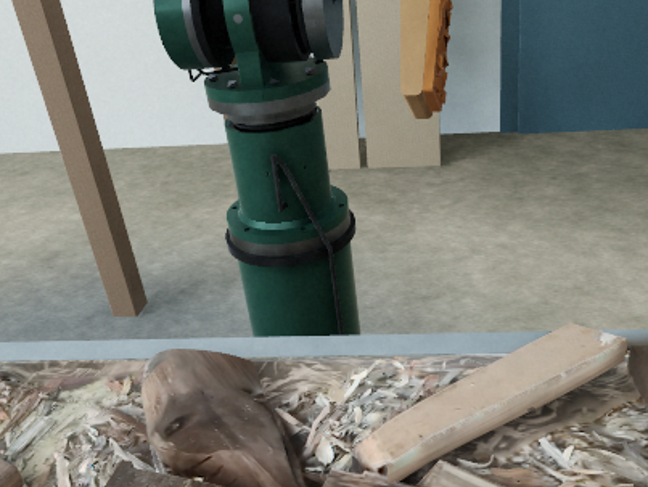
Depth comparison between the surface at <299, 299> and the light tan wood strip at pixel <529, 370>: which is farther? the surface at <299, 299>
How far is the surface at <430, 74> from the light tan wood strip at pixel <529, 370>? ~26.0 centimeters
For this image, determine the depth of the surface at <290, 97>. ~62.6 centimeters
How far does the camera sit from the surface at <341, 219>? ~71.3 centimeters
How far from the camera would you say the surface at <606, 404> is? ~37.1 centimeters
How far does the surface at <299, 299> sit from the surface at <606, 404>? ~39.7 centimeters
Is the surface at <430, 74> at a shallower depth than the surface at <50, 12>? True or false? true
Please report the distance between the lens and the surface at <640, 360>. ~35.1 centimeters
